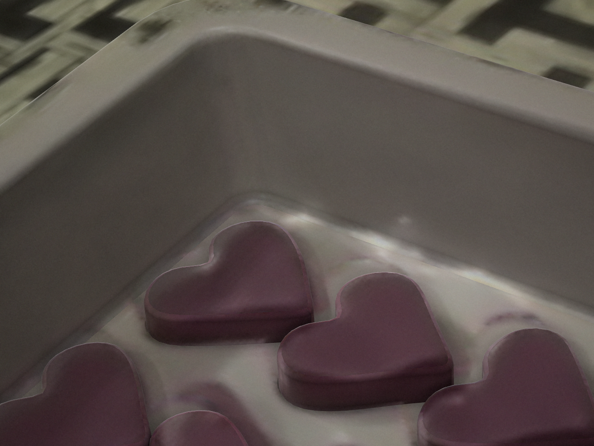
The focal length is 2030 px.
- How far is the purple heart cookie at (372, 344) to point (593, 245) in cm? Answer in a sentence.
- The distance from the purple heart cookie at (372, 344) to point (593, 245) is 6.1cm.
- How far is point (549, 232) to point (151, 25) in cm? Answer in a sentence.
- A string stretched from point (549, 232) to point (151, 25) would measure 12.1cm.
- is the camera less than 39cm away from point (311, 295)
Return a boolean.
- false
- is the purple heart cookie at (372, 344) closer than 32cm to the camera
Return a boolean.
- false
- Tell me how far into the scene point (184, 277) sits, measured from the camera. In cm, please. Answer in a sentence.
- By my estimate, point (184, 277) is 51.3cm from the camera.
